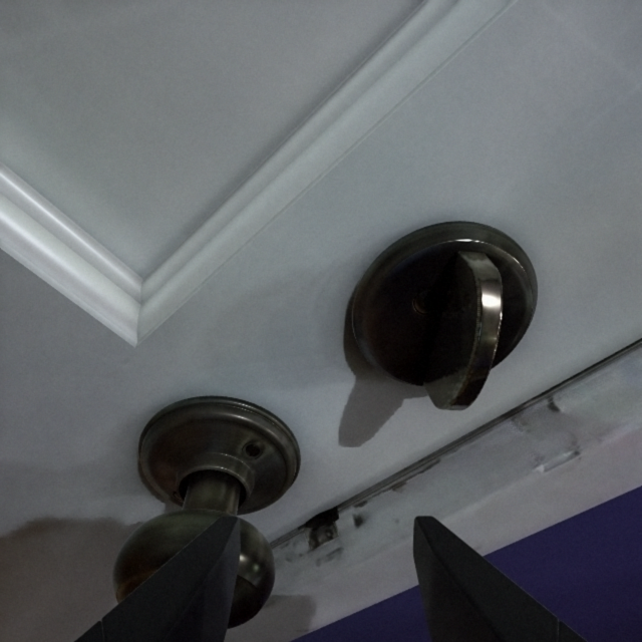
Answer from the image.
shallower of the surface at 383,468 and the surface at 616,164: The surface at 616,164
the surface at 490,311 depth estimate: 10.2 centimetres
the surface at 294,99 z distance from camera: 12.0 centimetres
